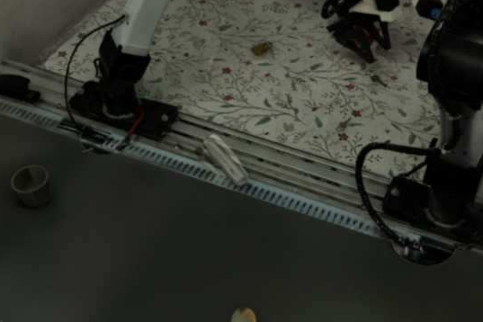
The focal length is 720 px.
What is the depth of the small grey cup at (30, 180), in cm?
117.7
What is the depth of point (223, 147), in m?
1.22
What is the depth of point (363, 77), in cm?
139.7
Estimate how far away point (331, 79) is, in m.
1.39
